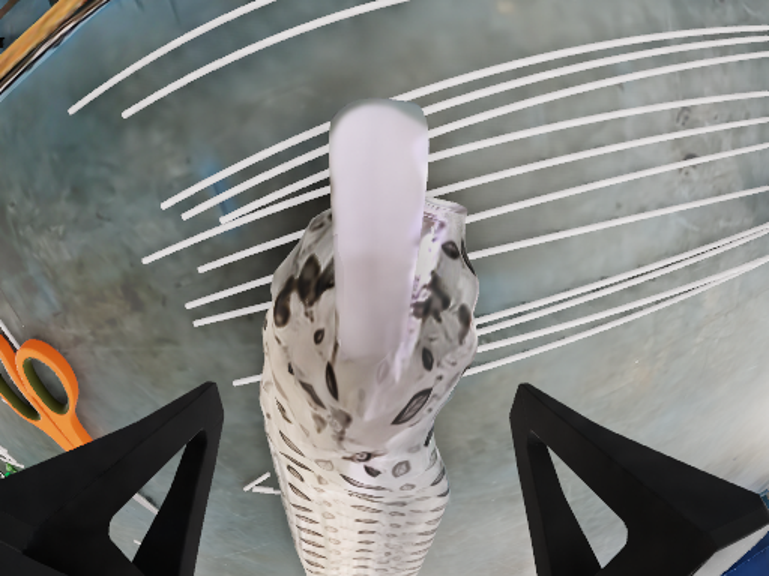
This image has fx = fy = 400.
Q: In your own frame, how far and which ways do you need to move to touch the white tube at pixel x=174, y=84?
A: 6.0 cm to the left, 9.1 cm up, 3.8 cm forward
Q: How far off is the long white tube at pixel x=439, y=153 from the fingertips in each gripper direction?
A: 2.4 cm to the right, 6.4 cm up, 4.3 cm forward
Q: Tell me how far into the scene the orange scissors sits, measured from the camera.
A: 15.0 cm
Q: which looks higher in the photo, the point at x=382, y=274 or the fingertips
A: the point at x=382, y=274
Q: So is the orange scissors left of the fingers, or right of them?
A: left
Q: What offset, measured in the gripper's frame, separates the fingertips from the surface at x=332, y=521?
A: 2.4 cm to the left, 13.2 cm down, 3.7 cm forward
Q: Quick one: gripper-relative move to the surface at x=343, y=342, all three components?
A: 0.6 cm to the left, 1.6 cm up, 0.9 cm forward
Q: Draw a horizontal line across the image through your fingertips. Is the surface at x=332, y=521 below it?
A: yes
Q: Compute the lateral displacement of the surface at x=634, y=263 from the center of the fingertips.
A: 11.6 cm to the right
